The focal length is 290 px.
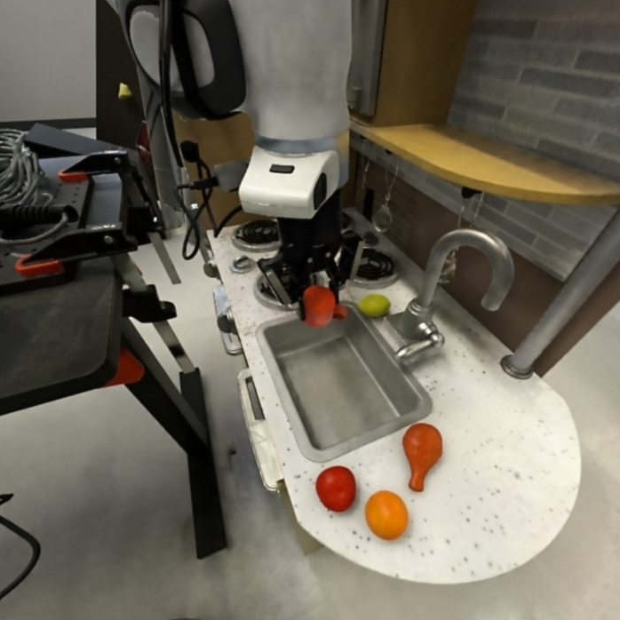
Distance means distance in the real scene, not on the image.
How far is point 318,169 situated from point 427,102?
0.266 meters

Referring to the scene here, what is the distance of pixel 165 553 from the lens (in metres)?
0.687

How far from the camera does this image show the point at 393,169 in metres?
0.586

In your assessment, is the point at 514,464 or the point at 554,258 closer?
the point at 514,464

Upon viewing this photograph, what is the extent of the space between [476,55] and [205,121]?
0.463 m

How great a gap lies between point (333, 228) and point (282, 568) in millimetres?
798

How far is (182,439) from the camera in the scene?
0.764m

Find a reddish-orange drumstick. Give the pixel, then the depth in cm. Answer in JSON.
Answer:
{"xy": [418, 454], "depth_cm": 29.0}

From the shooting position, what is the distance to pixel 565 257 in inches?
12.25

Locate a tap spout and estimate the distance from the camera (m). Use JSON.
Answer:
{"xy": [426, 291], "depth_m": 0.384}

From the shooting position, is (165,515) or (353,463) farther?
(165,515)

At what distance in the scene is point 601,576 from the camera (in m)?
0.570

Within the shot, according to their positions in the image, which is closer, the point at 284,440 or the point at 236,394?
the point at 284,440

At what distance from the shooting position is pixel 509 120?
354mm

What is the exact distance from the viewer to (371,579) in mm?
609

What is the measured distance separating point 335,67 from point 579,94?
23.8cm

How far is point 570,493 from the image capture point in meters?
0.267

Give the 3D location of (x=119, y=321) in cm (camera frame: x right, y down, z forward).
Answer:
(-18.7, 1.9, 31.4)

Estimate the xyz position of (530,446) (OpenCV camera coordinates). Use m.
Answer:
(0.270, 0.169, 0.309)
